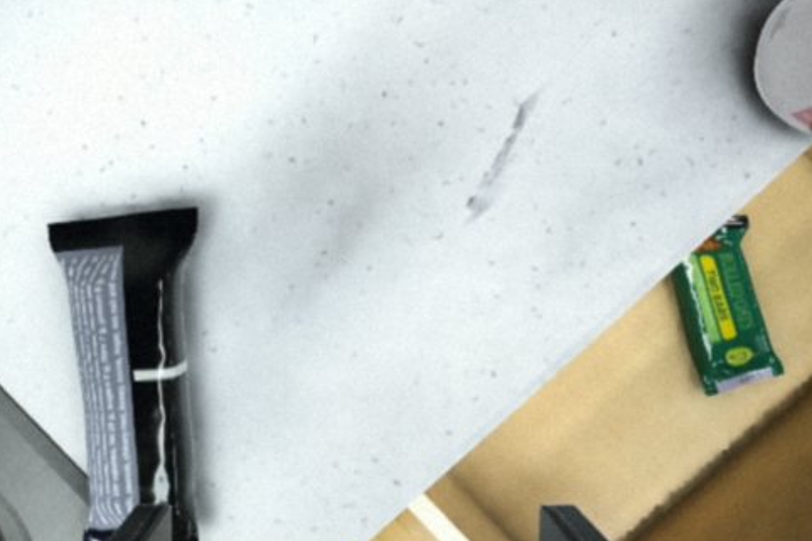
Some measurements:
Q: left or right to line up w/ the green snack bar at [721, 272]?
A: Right.
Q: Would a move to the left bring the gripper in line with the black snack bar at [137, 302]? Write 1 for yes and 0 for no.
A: 1
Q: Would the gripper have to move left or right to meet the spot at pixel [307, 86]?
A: Left.
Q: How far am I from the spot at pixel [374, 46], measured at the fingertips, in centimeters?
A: 16.6 cm.
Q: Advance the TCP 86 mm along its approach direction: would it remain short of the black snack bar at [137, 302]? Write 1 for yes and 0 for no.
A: 0
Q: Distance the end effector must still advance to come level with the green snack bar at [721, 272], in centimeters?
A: 20.5 cm.
